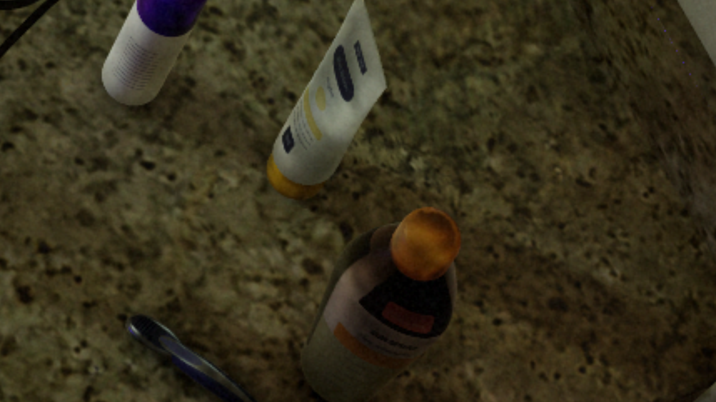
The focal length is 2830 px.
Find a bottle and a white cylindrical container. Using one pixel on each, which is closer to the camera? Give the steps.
Bottle: at (404, 311), depth ≈ 143.9 cm
White cylindrical container: at (126, 82), depth ≈ 159.2 cm
Depths: 143.9 < 159.2
Answer: bottle
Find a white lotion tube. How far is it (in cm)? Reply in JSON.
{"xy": [322, 132], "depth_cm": 154.0}
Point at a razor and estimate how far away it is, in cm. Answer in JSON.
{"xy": [192, 362], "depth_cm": 153.6}
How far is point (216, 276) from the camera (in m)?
1.582
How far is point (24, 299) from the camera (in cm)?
154.8
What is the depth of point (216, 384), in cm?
153.0
